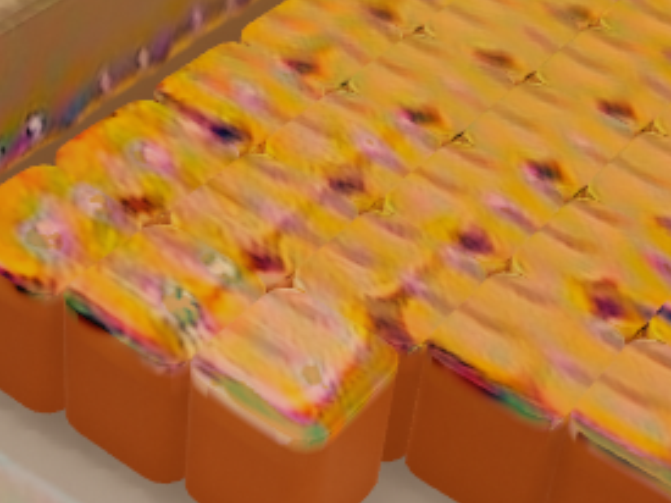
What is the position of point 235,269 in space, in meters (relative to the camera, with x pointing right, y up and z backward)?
(-0.019, -0.004, -0.305)

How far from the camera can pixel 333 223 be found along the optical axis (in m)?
0.318

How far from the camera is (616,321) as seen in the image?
0.999 feet

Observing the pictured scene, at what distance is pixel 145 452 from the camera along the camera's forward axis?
0.995 ft

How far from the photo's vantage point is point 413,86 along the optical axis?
355 millimetres

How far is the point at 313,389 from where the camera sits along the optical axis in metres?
0.283

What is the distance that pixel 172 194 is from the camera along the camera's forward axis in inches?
12.58

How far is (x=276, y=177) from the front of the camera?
0.327 meters

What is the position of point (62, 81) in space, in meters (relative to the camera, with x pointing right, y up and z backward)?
(-0.061, 0.038, -0.350)

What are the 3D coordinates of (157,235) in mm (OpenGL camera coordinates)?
(-35, 3, -310)

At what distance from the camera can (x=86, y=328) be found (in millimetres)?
293

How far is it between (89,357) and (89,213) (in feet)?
0.103

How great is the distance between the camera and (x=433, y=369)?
0.968ft
